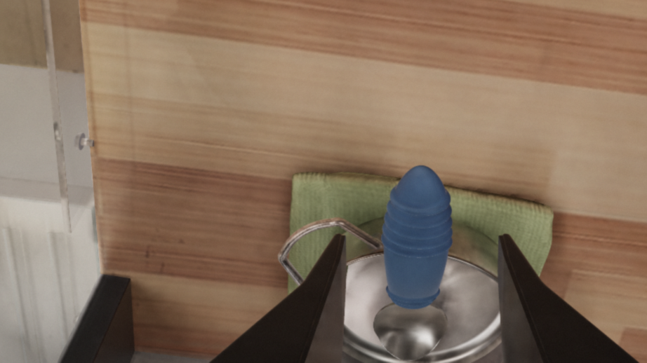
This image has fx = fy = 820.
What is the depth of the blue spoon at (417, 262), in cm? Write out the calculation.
True span ≈ 2.2 cm
Edges: (384, 261), (446, 264)
Span in pixels = √((446 − 384)² + (264 − 261)²) = 62 px
Depth = focal length × true span ÷ span in pixels = 820 × 2.2 ÷ 62 = 29.1 cm
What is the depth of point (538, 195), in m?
0.335
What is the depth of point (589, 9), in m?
0.293
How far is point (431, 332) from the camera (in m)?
0.361
